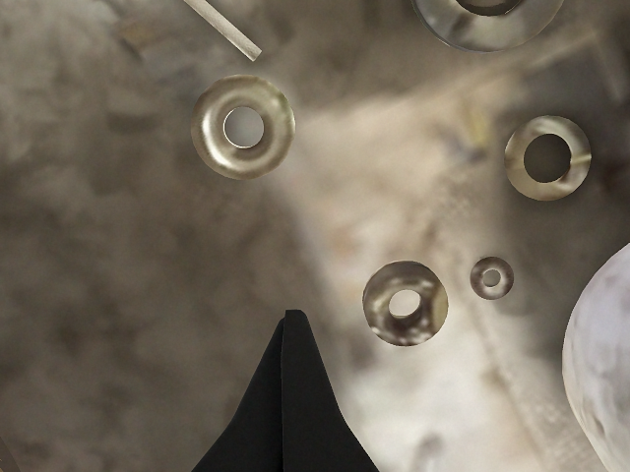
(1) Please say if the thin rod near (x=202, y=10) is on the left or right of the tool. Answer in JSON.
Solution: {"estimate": "left"}
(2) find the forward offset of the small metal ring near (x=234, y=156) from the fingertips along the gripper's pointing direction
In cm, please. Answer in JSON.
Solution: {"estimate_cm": 14.0}
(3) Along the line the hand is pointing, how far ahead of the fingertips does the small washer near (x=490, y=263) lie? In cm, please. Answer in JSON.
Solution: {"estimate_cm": 12.6}
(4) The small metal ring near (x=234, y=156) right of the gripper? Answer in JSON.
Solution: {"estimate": false}
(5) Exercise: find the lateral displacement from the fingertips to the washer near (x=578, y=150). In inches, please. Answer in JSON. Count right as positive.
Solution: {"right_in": 4.3}
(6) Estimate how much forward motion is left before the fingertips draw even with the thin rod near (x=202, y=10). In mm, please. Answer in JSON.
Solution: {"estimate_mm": 172}
